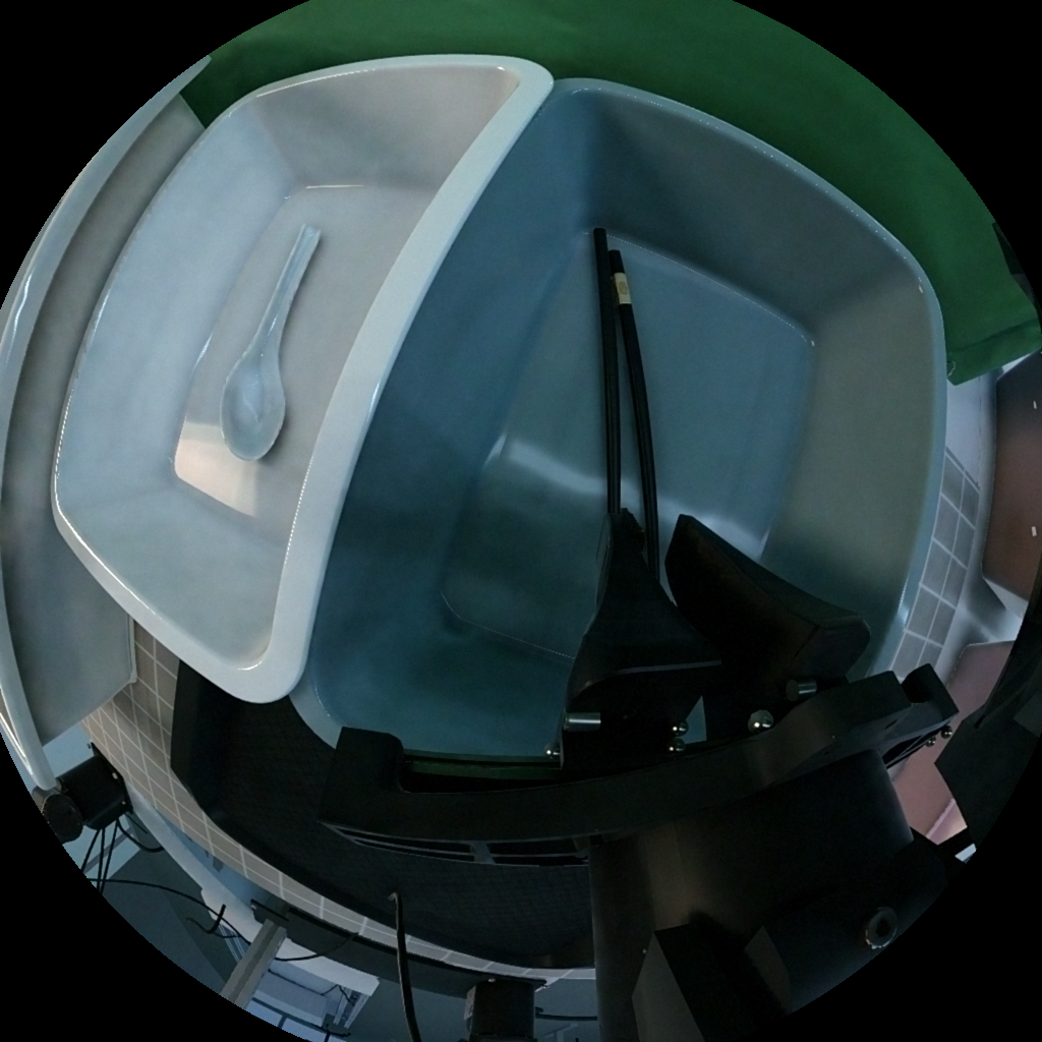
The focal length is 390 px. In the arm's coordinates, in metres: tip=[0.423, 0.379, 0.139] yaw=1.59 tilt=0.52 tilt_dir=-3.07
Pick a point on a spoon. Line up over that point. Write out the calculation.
Spoon: at (241, 396)
Where the gripper would land: (606, 525)
Offset right in the picture ≈ -0.202 m
Offset up in the picture ≈ 0.069 m
Picture right, in the arm's axes = (cos(yaw), sin(yaw)) = (cos(1.59), sin(1.59)) = (-0.019, 1.000)
Picture up, in the arm's axes = (-sin(yaw), cos(yaw)) = (-1.000, -0.019)
Move = offset right × picture right + offset up × picture up = -0.202 × (-0.019, 1.000) + 0.069 × (-1.000, -0.019) = (-0.065, -0.203) m
Goal = tip + move = (0.423, 0.379) + (-0.065, -0.203) = (0.358, 0.176) m
Length of the move = √((-0.065)² + (-0.203)²) = 0.213 m
Lined up already (within 0.02 m)? 0.213 ≥ 0.02, so no
